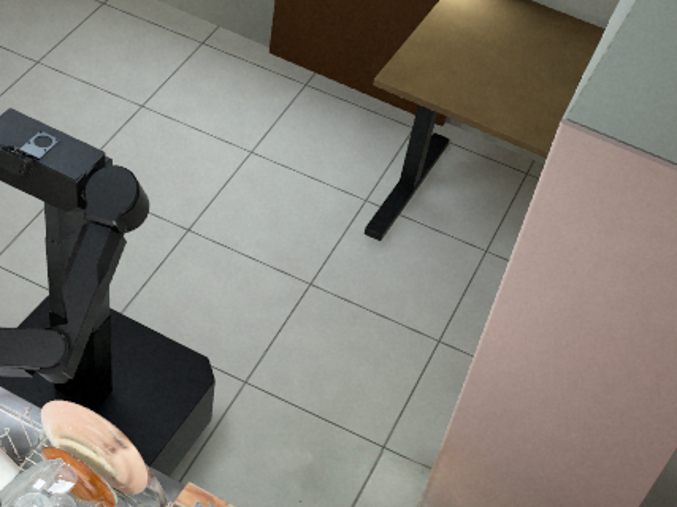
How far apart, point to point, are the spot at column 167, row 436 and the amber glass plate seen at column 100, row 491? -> Close to 95 cm.
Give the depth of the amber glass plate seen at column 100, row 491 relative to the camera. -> Close to 230 cm.
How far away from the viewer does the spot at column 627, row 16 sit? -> Looks like 222 cm.
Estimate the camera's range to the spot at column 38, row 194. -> Looks like 253 cm.
